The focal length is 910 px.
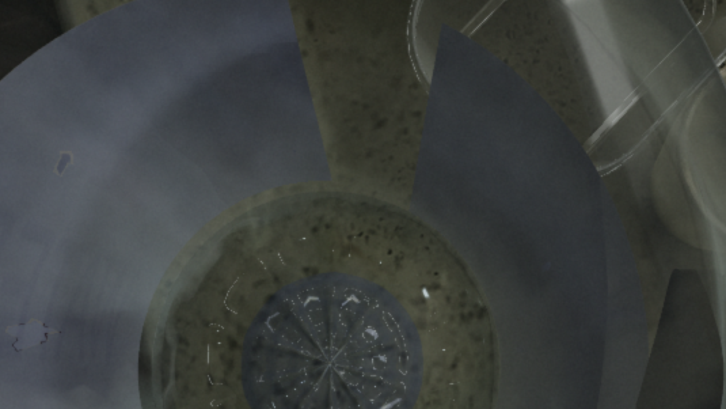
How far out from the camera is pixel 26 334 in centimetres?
13.8

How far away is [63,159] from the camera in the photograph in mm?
127

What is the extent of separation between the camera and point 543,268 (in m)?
0.143

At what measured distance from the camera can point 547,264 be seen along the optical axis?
0.139m

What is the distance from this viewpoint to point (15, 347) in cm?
13.4

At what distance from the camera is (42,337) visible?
0.144m

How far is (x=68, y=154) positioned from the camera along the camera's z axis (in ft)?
0.416

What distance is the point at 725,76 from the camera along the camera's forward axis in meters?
0.415
